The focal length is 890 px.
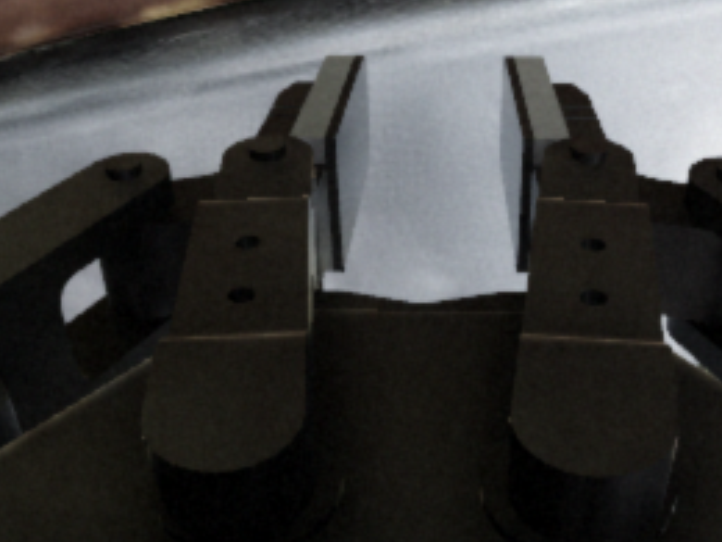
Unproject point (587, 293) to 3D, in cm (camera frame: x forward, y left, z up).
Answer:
(7.8, -2.0, -0.2)

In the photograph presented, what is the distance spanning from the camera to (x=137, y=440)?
7.3 centimetres

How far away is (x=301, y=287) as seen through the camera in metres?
0.080

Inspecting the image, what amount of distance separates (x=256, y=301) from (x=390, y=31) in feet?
0.484

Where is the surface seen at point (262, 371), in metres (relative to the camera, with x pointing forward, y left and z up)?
(0.067, 0.007, -0.008)

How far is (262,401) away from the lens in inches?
2.51

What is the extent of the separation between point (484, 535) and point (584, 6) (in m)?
0.169

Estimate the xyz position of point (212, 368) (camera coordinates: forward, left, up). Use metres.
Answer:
(0.067, 0.011, -0.008)

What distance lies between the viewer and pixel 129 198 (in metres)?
0.106

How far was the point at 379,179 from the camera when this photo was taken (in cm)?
23.4

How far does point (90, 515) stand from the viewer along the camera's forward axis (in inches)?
2.58

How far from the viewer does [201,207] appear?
93mm

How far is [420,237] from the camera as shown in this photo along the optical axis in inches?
9.55

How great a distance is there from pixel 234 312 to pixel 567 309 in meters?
0.029

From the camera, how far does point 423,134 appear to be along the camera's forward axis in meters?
0.225
